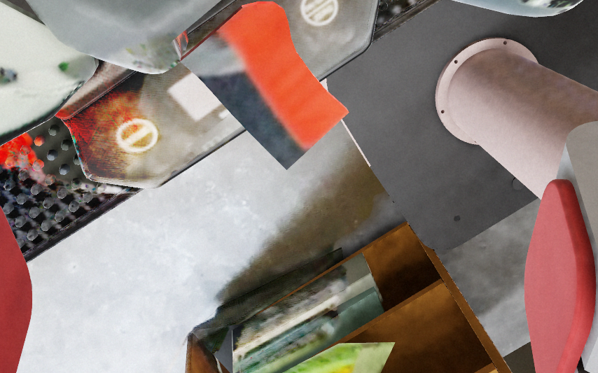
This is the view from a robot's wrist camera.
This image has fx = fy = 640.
ok so the point at (409, 21) and the point at (179, 147), which one is further away from the camera in this shot
Answer: The point at (409, 21).
From the camera, how far is the point at (425, 308)? (in meters) No need to be exact.
Answer: ~1.21 m.
Is the point at (345, 343) more in the foreground than the point at (293, 124)? Return a boolean.
Answer: False
the depth at the point at (440, 238)? (in meters) No need to be exact.
Answer: ~1.23 m.
How distant is the point at (409, 21) from the point at (435, 360)? (in meters) No need to be exact.
Answer: ~0.66 m.
Guess how far the point at (435, 360) is from the lens. (in meters) No need to be exact.
Answer: ~1.27 m.
